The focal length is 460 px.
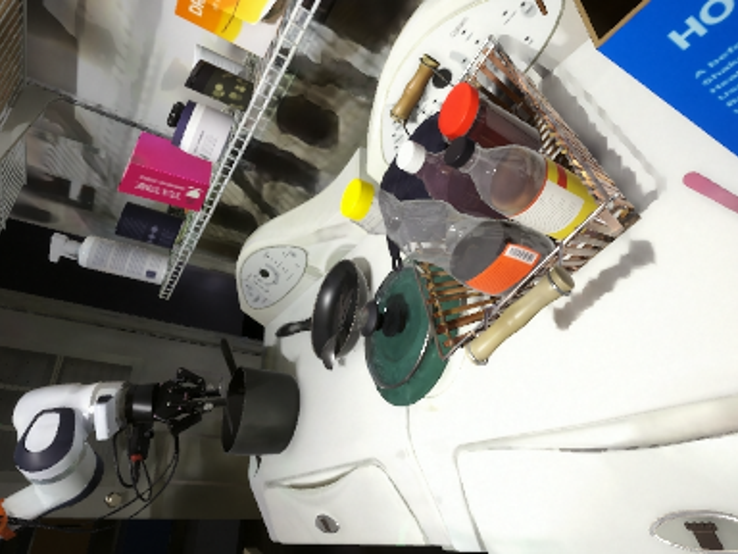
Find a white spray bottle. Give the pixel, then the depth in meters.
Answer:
(135, 256), 1.147 meters

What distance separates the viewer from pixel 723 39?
0.232 meters

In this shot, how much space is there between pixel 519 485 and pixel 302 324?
1.967 ft

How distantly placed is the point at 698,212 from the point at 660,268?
5.6 centimetres

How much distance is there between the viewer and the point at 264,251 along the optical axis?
111.4 cm

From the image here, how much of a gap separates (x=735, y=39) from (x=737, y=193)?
0.622ft

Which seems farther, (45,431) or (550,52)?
(45,431)

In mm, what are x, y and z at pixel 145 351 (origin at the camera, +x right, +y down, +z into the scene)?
(-1054, 348, 2182)

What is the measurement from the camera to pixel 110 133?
116.6 cm

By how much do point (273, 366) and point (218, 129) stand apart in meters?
0.648

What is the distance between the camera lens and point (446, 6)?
587 mm

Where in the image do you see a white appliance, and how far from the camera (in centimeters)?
(327, 514), 89.8 centimeters

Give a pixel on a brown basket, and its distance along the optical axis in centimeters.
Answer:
(491,335), 37.4 centimeters

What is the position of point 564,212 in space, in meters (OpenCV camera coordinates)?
(0.187, -0.062, 0.439)

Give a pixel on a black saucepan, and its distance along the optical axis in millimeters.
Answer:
(268, 426), 956 millimeters

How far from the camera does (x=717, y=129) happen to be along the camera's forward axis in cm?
28.1

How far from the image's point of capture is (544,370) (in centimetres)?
49.0

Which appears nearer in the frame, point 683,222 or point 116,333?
point 683,222

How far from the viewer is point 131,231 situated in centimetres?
107.1

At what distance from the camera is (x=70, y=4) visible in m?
0.897

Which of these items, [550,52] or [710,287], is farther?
[550,52]
